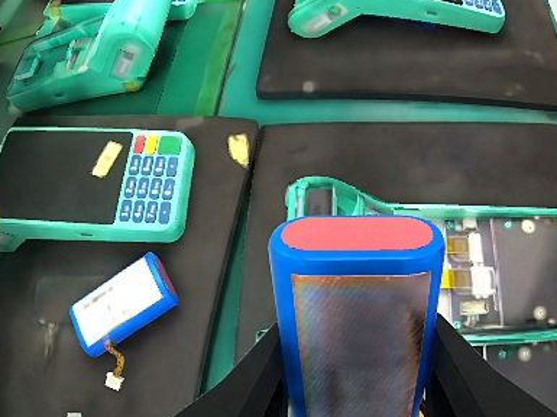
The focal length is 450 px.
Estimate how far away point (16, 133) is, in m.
0.253
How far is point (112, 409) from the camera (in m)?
0.232
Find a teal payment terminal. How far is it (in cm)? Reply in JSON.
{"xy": [99, 204], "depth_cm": 24.9}
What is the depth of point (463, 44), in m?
0.324
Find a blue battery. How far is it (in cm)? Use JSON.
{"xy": [333, 325], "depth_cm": 9.0}
